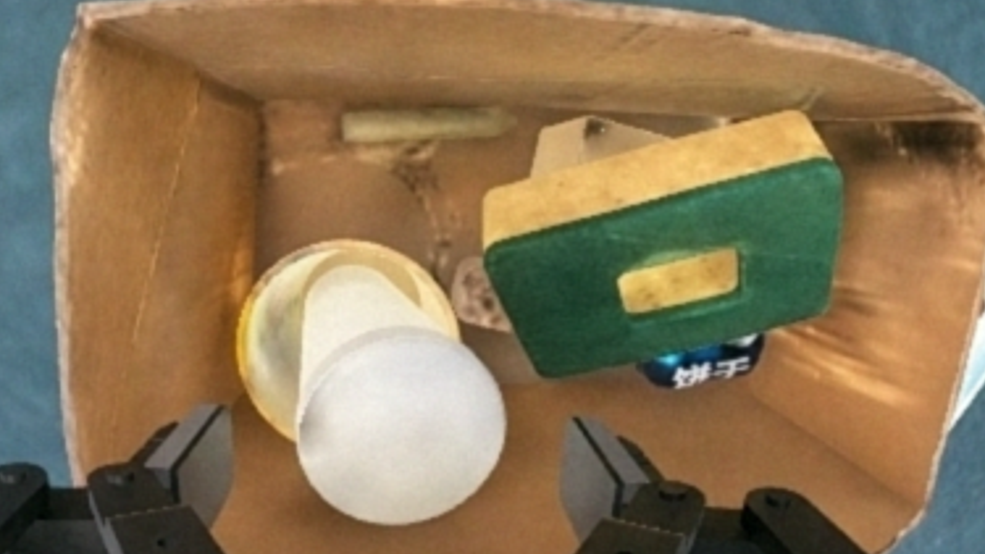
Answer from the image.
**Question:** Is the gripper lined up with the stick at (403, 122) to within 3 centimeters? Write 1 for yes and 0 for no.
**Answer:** 0

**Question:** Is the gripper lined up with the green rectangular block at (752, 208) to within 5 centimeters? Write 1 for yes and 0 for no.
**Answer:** 0

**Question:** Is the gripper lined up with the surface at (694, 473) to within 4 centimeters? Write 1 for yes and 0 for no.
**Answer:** 0

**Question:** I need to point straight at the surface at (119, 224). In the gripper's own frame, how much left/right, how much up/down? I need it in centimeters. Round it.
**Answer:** Left: 7 centimeters / up: 5 centimeters.

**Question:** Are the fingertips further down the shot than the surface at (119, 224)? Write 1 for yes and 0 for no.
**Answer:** 1.

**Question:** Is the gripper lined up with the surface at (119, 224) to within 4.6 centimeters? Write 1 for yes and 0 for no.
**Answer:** 0

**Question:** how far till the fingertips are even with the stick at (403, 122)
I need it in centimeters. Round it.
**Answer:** Roughly 13 centimeters.

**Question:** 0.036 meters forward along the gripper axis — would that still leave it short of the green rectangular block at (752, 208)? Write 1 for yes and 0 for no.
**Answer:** 0

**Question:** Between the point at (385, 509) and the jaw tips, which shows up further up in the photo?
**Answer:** The jaw tips.

